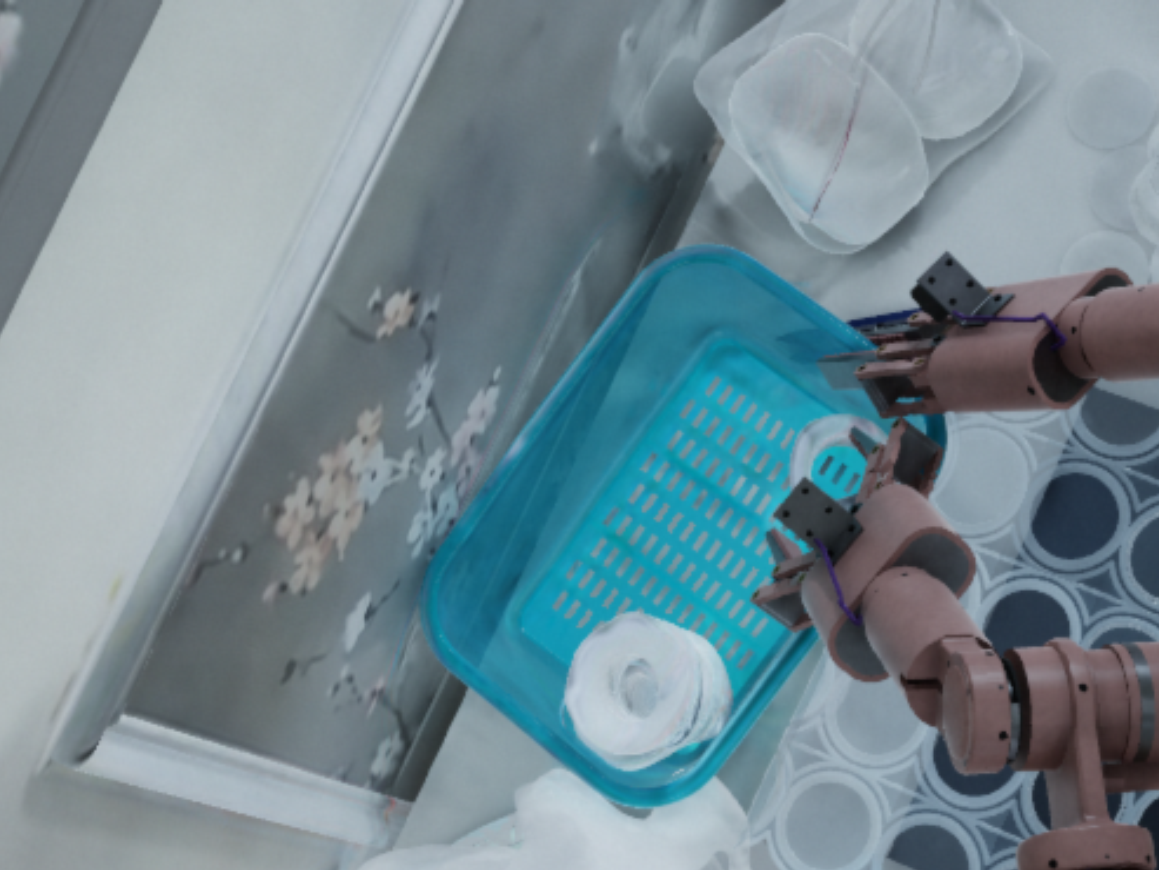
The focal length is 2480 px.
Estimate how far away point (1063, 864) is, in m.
1.077
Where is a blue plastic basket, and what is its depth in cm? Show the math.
Position in the image: (520, 652)
Endpoints: (522, 730), (834, 315)
Span in the image = sqrt((834 - 522)^2 + (730 - 315)^2) = 519 px
Real span: about 30.0 cm
Distance = focal length * real span / span in the image = 2480 * 30.0 / 519 = 143.4 cm
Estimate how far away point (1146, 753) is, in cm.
111.3
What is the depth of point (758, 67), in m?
1.444
